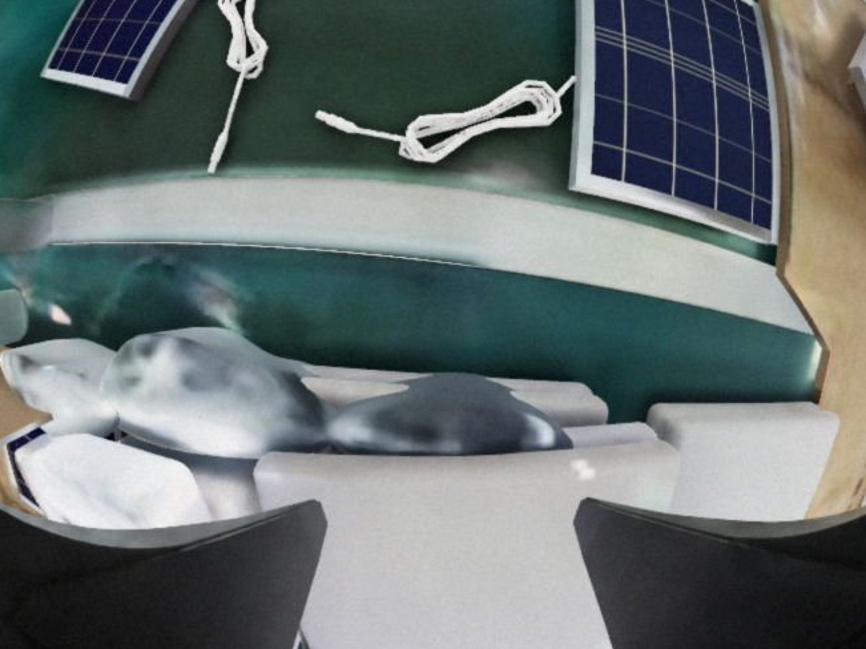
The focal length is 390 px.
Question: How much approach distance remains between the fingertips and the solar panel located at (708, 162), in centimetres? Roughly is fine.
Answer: 16 centimetres.

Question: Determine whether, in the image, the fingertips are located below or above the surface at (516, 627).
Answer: Above.

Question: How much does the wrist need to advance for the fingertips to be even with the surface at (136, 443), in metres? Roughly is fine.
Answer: 0.06 metres.

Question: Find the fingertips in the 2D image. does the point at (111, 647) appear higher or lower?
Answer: Lower.

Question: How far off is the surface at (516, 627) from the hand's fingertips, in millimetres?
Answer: 115 millimetres.

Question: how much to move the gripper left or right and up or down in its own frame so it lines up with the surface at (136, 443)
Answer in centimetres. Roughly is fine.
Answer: Left 18 centimetres / down 4 centimetres.

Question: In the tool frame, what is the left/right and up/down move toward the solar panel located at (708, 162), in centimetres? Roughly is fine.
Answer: Right 17 centimetres / up 10 centimetres.

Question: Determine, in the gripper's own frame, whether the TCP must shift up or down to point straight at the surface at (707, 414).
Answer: Down.

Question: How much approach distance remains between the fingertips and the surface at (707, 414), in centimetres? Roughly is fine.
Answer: 9 centimetres.

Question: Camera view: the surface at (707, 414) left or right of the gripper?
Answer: Right.

